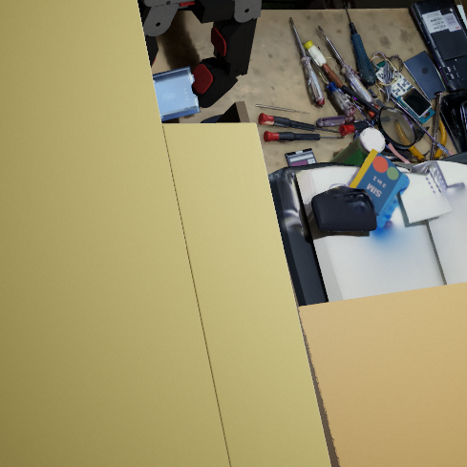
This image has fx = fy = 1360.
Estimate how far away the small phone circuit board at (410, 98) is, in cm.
190.9
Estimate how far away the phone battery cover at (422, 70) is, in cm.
192.9
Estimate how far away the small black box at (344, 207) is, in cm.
163.2
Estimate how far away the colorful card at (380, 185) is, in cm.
166.9
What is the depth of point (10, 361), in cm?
107.3
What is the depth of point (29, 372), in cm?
107.7
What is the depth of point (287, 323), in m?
1.200
